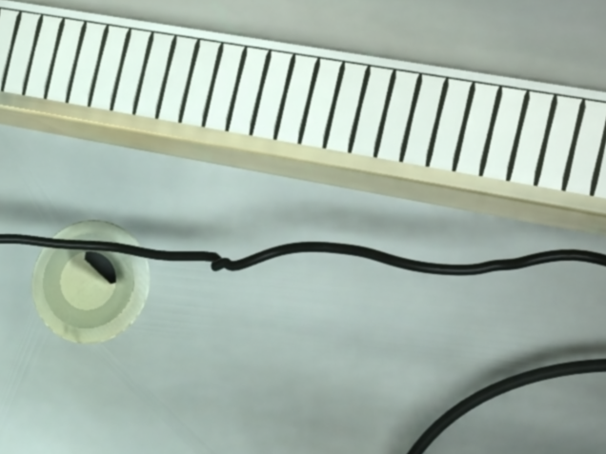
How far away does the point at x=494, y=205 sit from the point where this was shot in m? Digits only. 0.576
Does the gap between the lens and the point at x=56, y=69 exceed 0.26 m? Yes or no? yes
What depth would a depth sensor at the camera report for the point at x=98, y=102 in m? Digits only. 0.598
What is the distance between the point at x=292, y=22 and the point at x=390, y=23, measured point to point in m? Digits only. 0.055
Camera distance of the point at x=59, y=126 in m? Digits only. 0.628
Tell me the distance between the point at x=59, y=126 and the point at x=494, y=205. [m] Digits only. 0.239
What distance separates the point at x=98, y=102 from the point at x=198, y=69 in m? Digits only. 0.057
